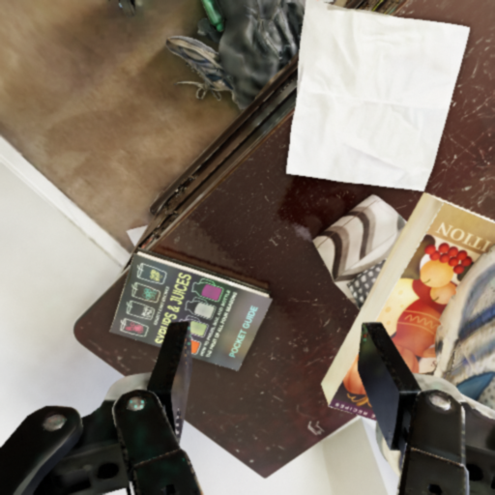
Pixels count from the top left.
the surface at 376,209 fingertip range: 434 millimetres
the box at 348,237 along-axis distance ahead of gripper: 376 millimetres
alignment offset from the gripper axis to the surface at 478,353: right: 154 millimetres, then down: 89 millimetres
the box at 348,237 side-to-side offset relative to the gripper: right: 123 millimetres
distance from fingertips to the surface at 490,309: 211 millimetres
the surface at 478,353 along-axis distance ahead of gripper: 112 millimetres
